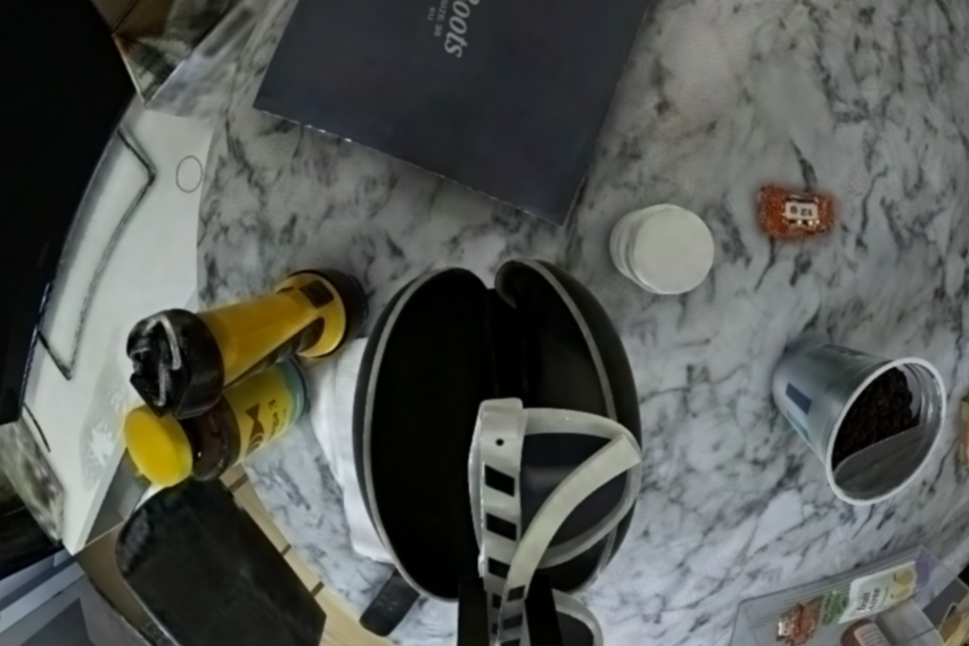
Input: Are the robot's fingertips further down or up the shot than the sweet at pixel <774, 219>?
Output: Down
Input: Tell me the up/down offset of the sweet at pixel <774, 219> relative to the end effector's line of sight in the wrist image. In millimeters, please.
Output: 109 up
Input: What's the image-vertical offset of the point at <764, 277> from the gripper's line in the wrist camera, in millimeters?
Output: 64 up
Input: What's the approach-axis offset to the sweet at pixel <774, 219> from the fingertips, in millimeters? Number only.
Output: 214
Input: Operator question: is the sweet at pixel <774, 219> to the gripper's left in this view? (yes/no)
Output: No
